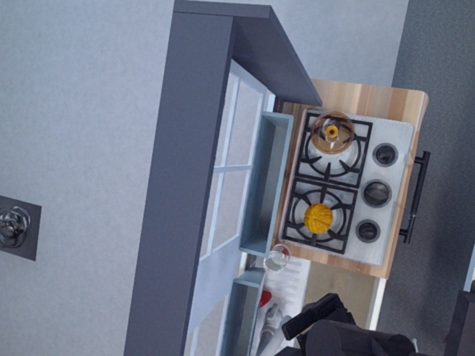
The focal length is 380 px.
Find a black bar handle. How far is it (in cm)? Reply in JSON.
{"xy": [415, 204], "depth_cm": 78.3}
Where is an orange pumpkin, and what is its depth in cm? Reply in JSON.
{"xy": [318, 221], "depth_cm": 74.0}
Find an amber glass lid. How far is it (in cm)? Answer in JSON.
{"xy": [338, 131], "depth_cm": 74.1}
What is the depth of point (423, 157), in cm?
77.6
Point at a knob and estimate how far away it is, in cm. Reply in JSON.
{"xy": [372, 194], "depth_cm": 74.1}
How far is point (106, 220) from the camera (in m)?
1.59
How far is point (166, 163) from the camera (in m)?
0.33
